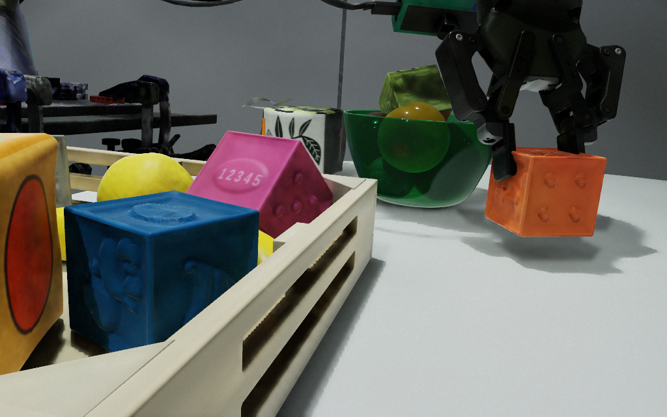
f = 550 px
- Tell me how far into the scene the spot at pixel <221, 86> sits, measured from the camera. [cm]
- 176.0cm
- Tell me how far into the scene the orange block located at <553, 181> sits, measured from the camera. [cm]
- 35.3cm
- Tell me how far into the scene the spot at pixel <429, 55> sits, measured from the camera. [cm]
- 162.4cm
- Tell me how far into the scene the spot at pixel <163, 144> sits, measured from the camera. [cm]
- 76.6cm
